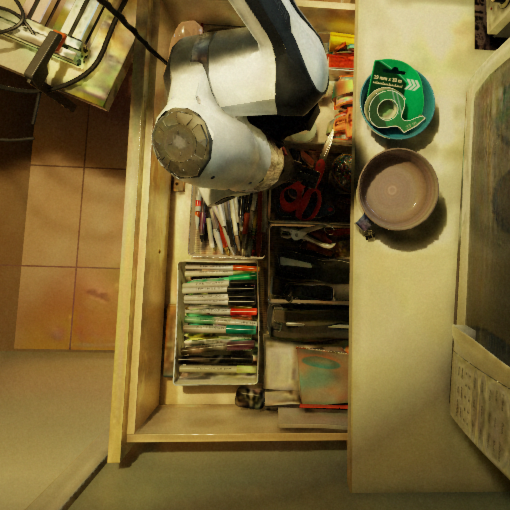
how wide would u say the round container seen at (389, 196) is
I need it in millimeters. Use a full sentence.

The real-world width of the round container seen at (389, 196) is close to 116 mm.

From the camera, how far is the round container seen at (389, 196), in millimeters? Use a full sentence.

The camera sees the round container seen at (389, 196) at a depth of 654 mm.

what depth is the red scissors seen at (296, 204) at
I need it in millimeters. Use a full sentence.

The depth of the red scissors seen at (296, 204) is 845 mm.

